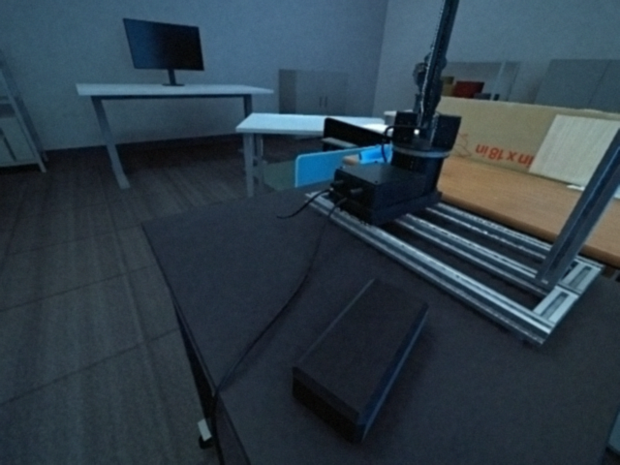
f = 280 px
(1) What's the camera depth reading for the power supply brick seen at column 335, row 383, in m? A rough figure will do. Digits only.
Solution: 0.19
(2) Give the depth of the point at column 590, row 456 relative to the camera. Report lengths in m. A rough figure will do. Digits only.
Solution: 0.19
(3) Where along the depth axis is the point at column 417, row 460, counting from the camera, in m? A rough figure will do. Digits only.
Solution: 0.19
(4) Does the point at column 220, row 454 lie beyond 0.1 metres of the camera?
Solution: yes
(5) What is the true 3D distance from the point at column 279, row 327 to the power supply brick seen at column 335, row 383, in m? A rough figure will do. Digits only.
Solution: 0.10
